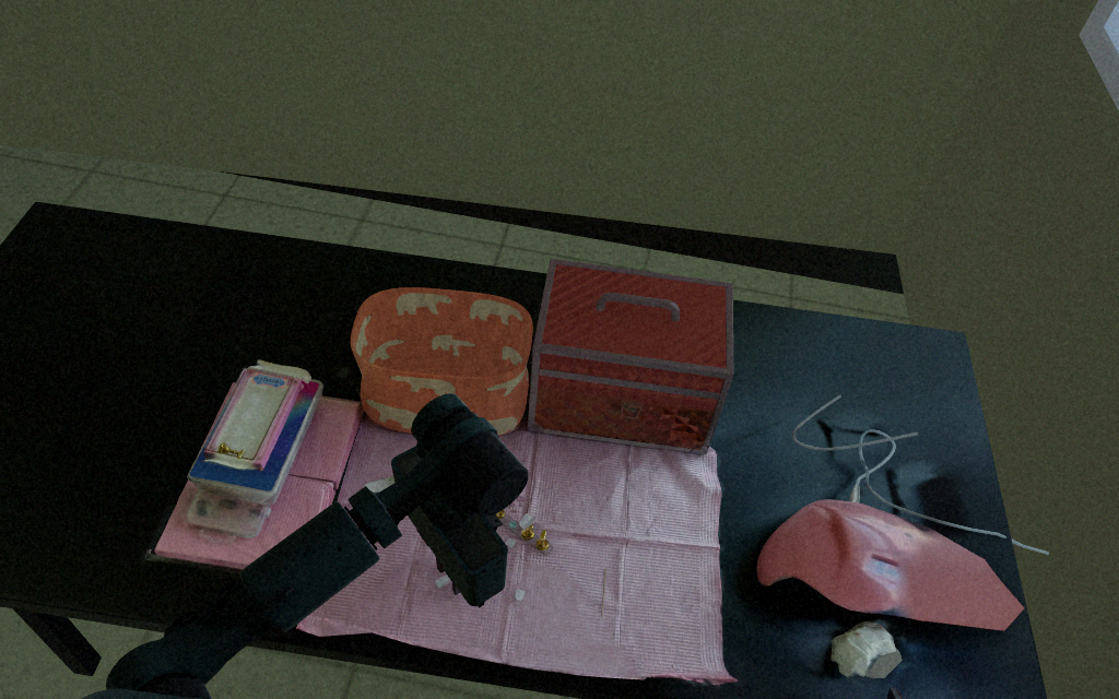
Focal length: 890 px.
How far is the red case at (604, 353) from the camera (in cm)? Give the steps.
Real size ~ 22.7 cm
Edge pixels: (533, 343), (733, 371)
Size in the image = sqrt((733 - 533)**2 + (371 - 343)**2) = 202 px
Depth = focal length * real size / size in the image = 890 * 22.7 / 202 = 100.0 cm
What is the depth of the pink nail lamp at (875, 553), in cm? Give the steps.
Real size ~ 27.4 cm
Edge pixels: (779, 526), (1009, 591)
Size in the image = sqrt((1009 - 779)**2 + (591 - 526)**2) = 239 px
Depth = focal length * real size / size in the image = 890 * 27.4 / 239 = 102.0 cm
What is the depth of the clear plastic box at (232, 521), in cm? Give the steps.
Real size ~ 8.5 cm
Edge pixels: (187, 512), (261, 528)
Size in the image = sqrt((261 - 187)**2 + (528 - 512)**2) = 76 px
Depth = focal length * real size / size in the image = 890 * 8.5 / 76 = 99.5 cm
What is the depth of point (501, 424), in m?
1.09
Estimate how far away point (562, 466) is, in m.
1.09
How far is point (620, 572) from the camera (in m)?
1.00
